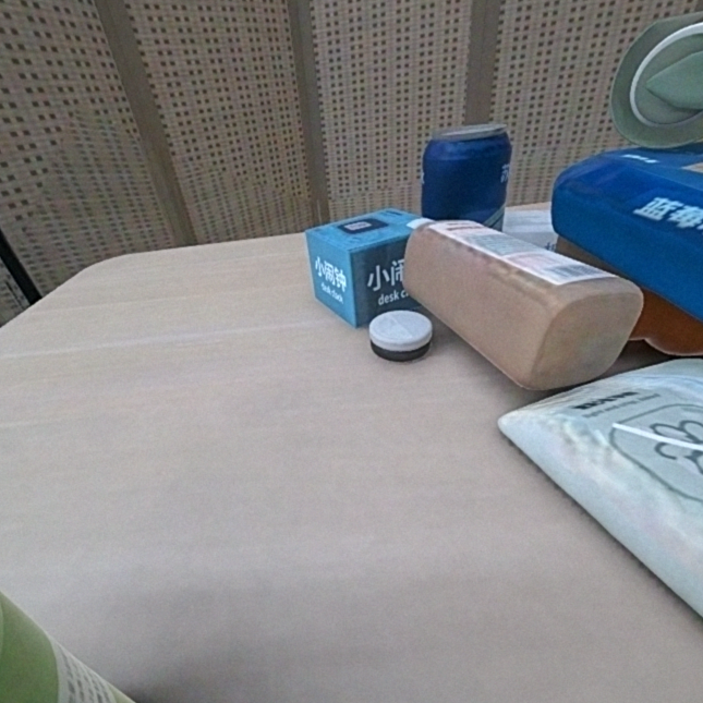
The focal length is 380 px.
The round disc at pixel (408, 344) sits 0.241 m from the camera.
Seen from the camera, the lint roller at pixel (676, 99) lies at a depth of 0.208 m.
The spot at (101, 129) is at a depth of 0.728 m.
The light brown drink bottle at pixel (565, 312) is at a depth of 0.165 m.
Seen from the camera, the spot at (693, 2) lies at a depth of 0.942 m.
